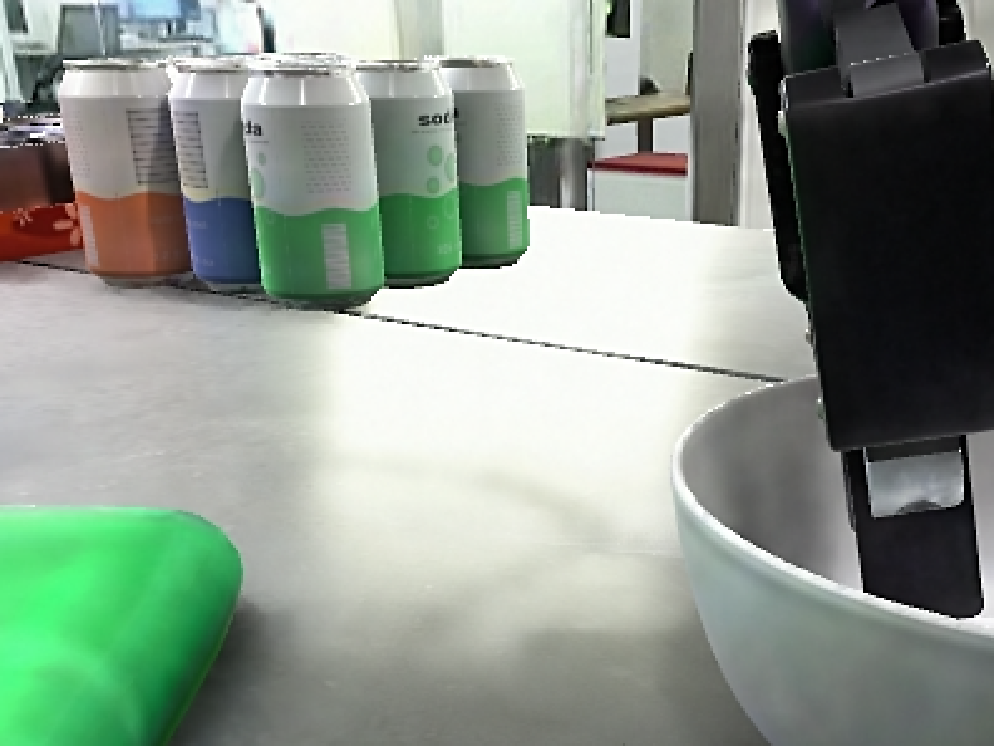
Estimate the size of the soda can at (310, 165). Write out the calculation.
Real size: about 12.3 cm
Edges: (302, 65), (322, 311)
Apparent size = sqrt((322 - 302)^2 + (311 - 65)^2) = 247 px
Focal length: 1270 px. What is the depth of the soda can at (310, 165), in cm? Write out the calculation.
Distance = focal length * real size / apparent size = 1270 * 12.3 / 247 = 63.2 cm
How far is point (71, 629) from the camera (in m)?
0.288
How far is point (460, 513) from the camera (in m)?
0.418
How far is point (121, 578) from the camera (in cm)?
30.9
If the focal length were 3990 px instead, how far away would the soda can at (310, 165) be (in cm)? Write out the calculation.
Distance = focal length * real size / apparent size = 3990 * 12.3 / 247 = 198.7 cm
